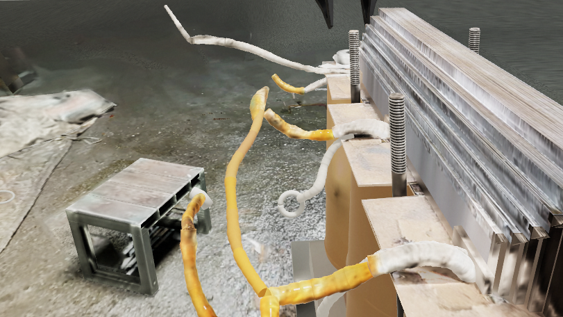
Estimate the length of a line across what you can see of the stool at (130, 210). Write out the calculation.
Physical size ≈ 28.7 cm
Edge pixels: (95, 282), (156, 160)
Apparent size = √((156 - 95)² + (282 - 160)²) = 136 px
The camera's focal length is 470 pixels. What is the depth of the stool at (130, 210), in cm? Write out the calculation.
Depth = focal length · physical size / apparent size = 470 · 28.7 / 136 = 99.2 cm
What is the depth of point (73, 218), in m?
0.935
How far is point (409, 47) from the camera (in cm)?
48.6
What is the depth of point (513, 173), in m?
0.265
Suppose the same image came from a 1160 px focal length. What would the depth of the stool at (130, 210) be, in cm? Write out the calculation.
Depth = focal length · physical size / apparent size = 1160 · 28.7 / 136 = 244.8 cm
